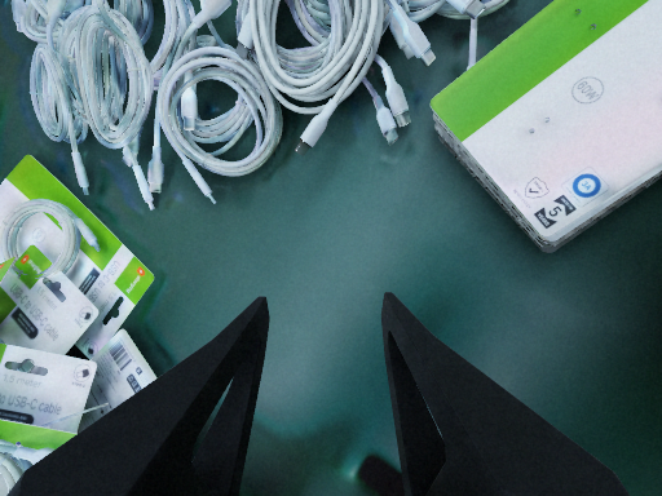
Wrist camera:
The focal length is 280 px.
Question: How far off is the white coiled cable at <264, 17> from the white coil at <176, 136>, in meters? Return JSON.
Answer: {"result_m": 0.099}

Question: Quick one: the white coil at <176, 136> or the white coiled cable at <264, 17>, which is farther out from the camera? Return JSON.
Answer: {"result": "white coil"}

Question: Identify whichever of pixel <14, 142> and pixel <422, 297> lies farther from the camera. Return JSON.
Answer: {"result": "pixel <14, 142>"}

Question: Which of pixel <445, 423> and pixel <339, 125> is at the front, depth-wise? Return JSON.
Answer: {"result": "pixel <445, 423>"}

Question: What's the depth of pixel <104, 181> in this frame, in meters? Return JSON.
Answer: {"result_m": 0.254}

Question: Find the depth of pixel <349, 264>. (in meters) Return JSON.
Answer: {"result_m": 0.199}

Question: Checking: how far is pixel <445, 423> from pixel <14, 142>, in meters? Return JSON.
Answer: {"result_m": 0.430}

